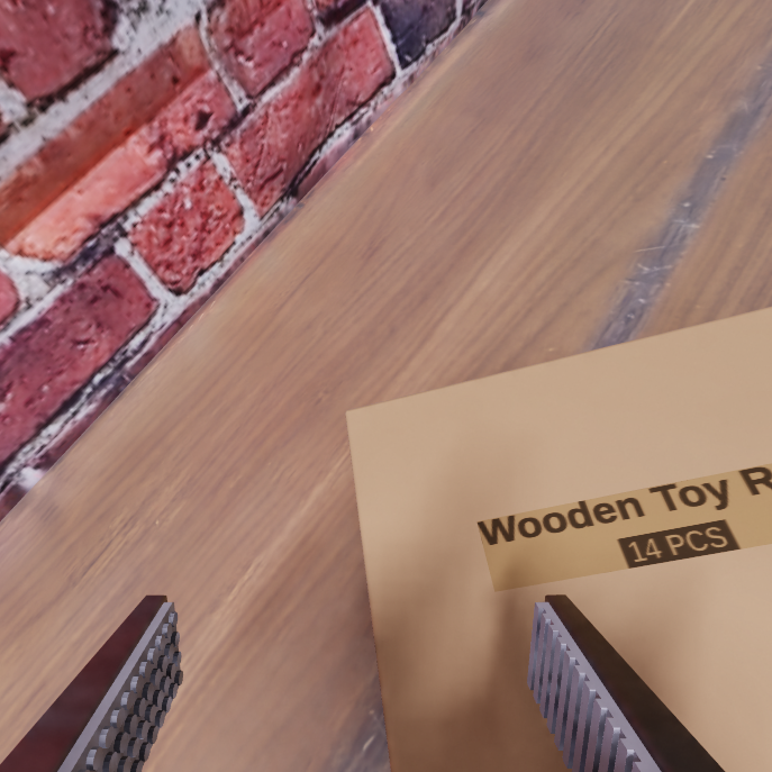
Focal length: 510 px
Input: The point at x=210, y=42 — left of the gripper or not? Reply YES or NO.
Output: YES
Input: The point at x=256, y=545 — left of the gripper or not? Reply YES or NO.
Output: YES
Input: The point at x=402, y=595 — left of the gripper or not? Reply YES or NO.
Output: NO
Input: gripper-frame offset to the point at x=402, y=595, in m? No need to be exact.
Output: 0.02 right, 0.02 down, 0.04 forward
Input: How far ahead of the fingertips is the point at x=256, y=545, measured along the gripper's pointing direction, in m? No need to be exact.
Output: 0.14
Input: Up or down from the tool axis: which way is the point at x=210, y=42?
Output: up
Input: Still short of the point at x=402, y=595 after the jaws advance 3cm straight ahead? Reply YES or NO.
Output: YES
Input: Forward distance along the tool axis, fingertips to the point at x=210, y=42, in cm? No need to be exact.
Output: 27
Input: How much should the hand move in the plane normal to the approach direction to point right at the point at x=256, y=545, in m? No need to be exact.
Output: 0.05 left, 0.05 down
